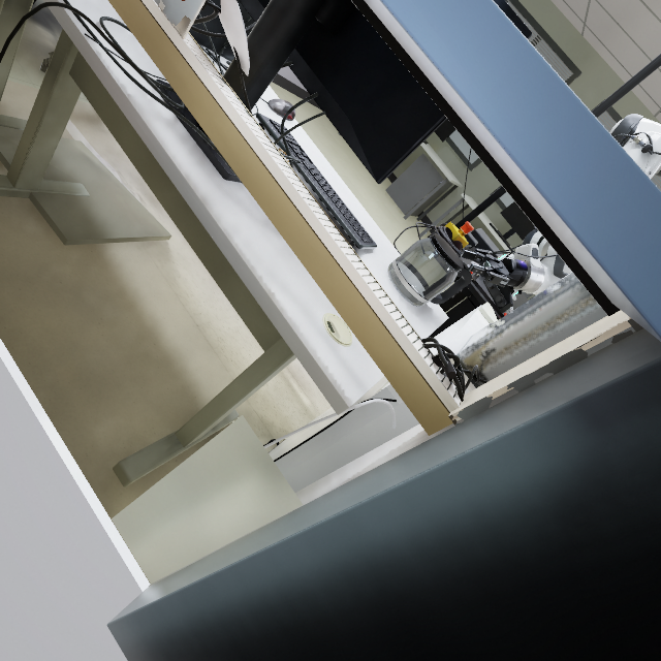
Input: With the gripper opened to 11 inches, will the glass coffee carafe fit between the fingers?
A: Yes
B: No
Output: A
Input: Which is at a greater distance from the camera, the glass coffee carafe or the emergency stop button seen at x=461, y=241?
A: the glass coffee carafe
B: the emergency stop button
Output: B
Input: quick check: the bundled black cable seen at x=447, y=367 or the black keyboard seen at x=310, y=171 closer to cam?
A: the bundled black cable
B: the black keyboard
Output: A
